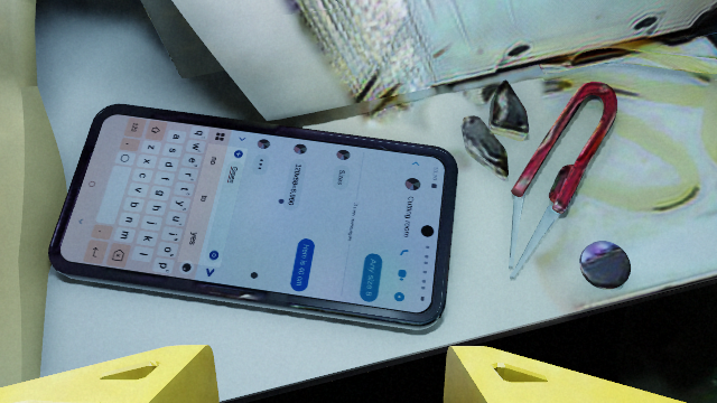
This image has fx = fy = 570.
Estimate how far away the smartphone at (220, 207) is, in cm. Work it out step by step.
Physical size: about 16.1 cm
Edges: (70, 185), (451, 241)
Apparent size = sqrt((451 - 70)^2 + (241 - 185)^2) = 385 px
Depth = focal length * physical size / apparent size = 570 * 16.1 / 385 = 23.8 cm
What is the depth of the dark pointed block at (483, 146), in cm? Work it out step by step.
Physical size: about 3.2 cm
Edges: (462, 121), (507, 176)
Apparent size = sqrt((507 - 462)^2 + (176 - 121)^2) = 71 px
Depth = focal length * physical size / apparent size = 570 * 3.2 / 71 = 25.7 cm
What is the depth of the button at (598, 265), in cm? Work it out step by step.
Physical size: about 2.1 cm
Edges: (579, 265), (630, 265)
Apparent size = 630 - 579 = 51 px
Depth = focal length * physical size / apparent size = 570 * 2.1 / 51 = 23.5 cm
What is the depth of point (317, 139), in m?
0.248
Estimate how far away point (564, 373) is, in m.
0.067
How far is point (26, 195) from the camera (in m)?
0.215
